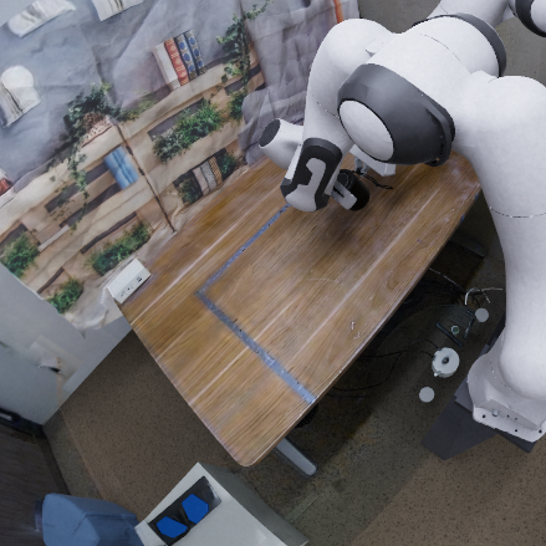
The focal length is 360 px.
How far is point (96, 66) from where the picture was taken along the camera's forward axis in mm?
710

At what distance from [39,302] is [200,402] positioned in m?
1.365

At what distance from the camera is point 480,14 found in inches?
16.29

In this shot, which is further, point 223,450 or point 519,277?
point 223,450

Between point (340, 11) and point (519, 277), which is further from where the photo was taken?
point (340, 11)

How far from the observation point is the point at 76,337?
1.892 metres

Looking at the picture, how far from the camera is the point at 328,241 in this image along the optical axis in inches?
38.46

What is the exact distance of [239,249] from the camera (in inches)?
41.78

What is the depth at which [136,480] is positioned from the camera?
157.8 centimetres

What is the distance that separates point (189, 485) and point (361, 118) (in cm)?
142.4

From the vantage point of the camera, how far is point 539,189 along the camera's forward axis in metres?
0.235

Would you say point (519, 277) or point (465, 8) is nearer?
point (519, 277)

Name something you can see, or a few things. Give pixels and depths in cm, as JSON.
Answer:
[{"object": "white box", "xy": [133, 280], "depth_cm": 107.3}]

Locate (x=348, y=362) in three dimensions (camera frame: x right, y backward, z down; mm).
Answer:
(170, -771, 200)

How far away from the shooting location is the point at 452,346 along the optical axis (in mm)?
1523

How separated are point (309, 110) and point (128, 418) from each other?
1.918 meters

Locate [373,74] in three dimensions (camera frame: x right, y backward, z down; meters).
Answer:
(0.085, -0.261, -0.168)

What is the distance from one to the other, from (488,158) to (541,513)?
1.612 metres
